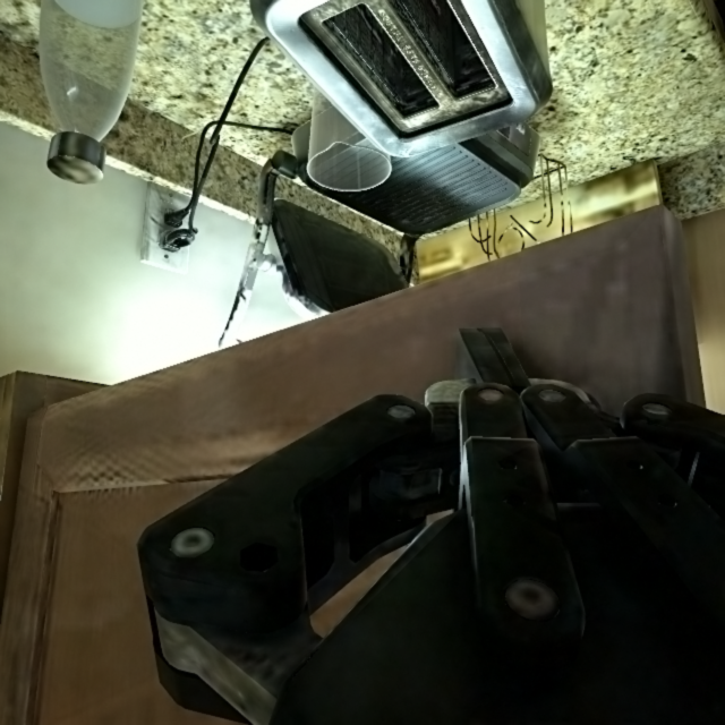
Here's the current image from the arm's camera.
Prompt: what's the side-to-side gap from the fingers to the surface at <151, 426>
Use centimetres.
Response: Left 13.3cm.

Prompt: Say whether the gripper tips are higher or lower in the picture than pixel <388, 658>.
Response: Higher.

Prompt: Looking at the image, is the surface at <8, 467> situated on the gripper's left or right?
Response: Left.

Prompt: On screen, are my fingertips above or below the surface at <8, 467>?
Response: Above.

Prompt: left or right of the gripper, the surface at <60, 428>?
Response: Left.

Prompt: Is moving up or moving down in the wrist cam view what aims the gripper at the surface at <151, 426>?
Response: Down.

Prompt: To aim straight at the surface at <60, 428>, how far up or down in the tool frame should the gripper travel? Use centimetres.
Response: Down 13.0cm.

